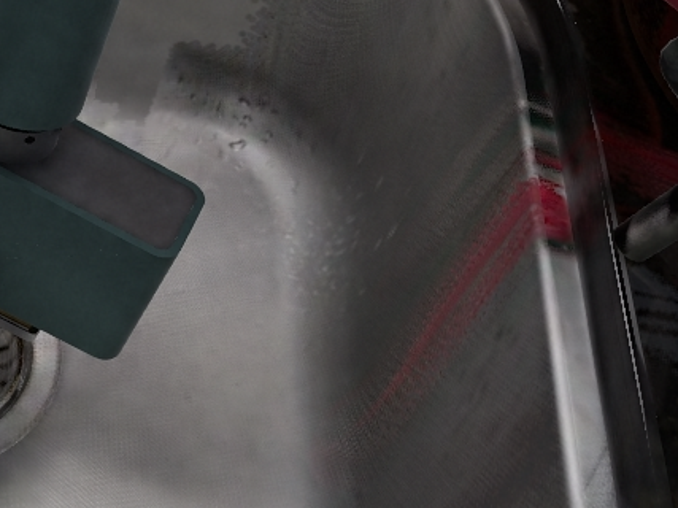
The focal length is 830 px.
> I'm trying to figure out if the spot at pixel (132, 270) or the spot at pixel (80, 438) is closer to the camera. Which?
spot at pixel (132, 270)
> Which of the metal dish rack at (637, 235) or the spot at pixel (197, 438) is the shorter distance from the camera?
metal dish rack at (637, 235)
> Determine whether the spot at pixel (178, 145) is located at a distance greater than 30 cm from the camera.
yes
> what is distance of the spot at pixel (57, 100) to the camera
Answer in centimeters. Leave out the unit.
26.6
